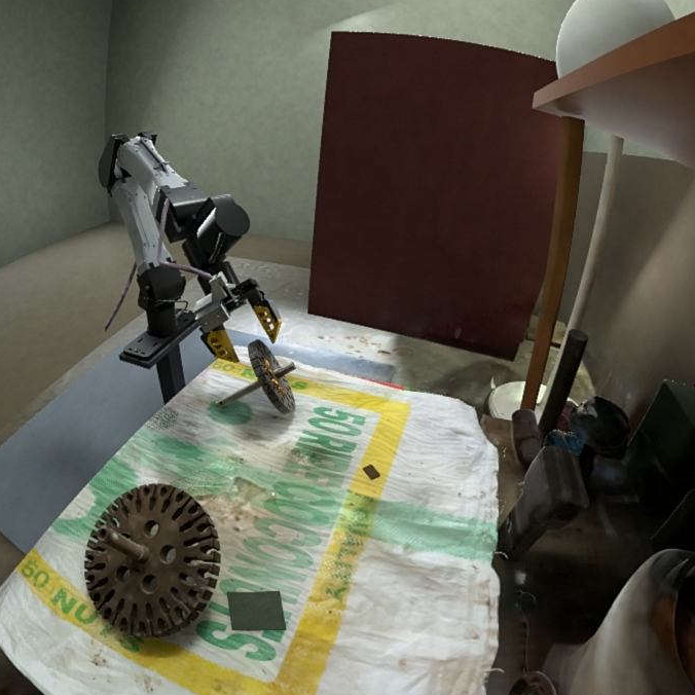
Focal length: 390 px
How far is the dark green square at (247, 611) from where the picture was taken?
328 millimeters.
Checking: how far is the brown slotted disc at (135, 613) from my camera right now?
282 millimeters.
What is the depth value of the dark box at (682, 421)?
500 millimeters.
